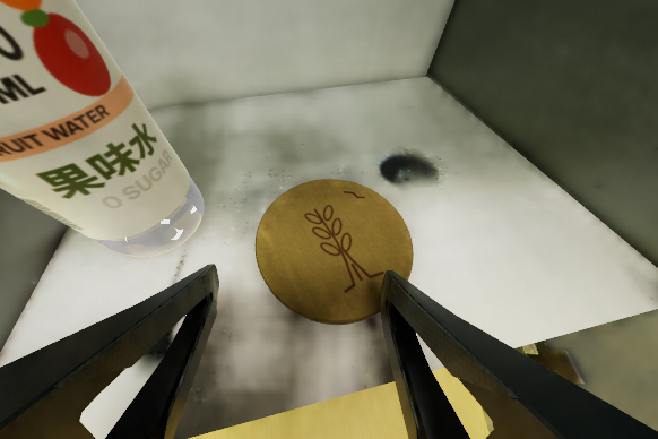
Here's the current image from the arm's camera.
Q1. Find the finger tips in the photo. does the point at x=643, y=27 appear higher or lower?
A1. higher

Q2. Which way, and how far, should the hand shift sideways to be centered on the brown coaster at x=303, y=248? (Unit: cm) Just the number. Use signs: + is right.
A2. +0.1

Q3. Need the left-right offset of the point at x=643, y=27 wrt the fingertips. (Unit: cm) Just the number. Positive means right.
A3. +19.0

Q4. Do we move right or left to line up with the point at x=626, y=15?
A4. right

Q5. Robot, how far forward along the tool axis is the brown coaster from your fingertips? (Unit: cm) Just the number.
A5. 3.1

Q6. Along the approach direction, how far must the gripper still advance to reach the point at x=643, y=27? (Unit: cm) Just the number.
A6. 7.5

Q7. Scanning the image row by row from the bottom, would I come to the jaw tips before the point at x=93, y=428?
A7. no

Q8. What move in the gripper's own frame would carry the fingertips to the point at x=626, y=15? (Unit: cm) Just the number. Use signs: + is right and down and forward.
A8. +18.8, -11.8, +8.5

